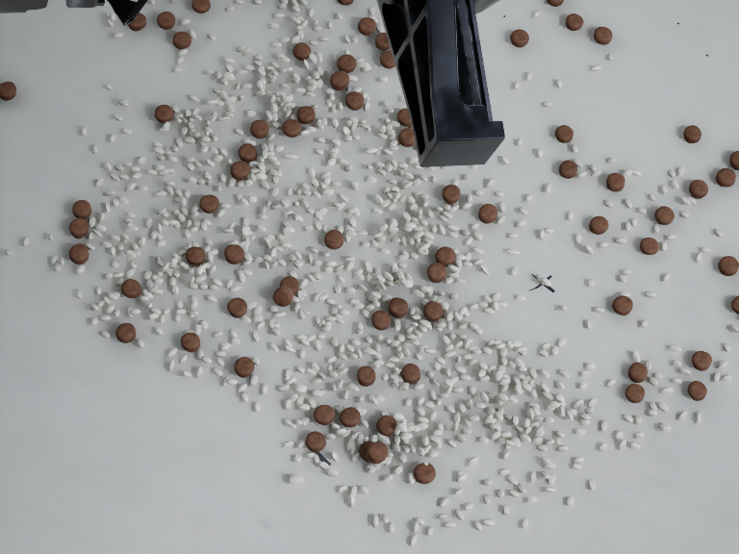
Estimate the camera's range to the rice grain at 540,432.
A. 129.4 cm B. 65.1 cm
B

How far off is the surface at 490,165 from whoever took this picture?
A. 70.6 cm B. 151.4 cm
A

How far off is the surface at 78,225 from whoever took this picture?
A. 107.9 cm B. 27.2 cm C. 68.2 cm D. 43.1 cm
C

